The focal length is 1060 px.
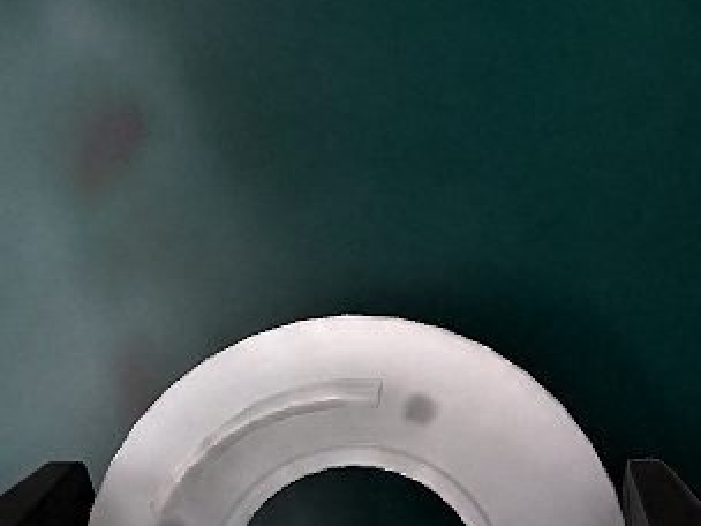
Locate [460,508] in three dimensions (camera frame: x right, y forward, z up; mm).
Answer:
(9, 85, -20)

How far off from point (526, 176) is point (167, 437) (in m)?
0.043

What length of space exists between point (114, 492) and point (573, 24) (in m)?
0.060

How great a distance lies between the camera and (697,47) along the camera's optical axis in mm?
101

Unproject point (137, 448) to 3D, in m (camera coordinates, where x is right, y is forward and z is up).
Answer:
(-0.017, 0.089, -0.015)

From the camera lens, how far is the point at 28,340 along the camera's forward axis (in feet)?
0.370

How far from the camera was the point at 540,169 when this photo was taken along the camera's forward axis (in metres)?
0.104

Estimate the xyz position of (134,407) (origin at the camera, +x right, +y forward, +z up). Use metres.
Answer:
(-0.022, 0.112, -0.015)

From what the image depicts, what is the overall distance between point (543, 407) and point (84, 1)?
0.061 metres

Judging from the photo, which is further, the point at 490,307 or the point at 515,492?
the point at 490,307

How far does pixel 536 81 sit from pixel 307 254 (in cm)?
2.9

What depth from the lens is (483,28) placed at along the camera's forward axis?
0.104 meters

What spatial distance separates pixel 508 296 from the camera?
0.347 feet

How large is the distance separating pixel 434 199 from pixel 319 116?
1.4 cm

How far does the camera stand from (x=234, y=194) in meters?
0.109

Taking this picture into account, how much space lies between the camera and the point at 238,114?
4.24 inches

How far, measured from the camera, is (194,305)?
11.0cm

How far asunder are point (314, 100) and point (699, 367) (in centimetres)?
4.7

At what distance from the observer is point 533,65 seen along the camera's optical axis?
10.3cm
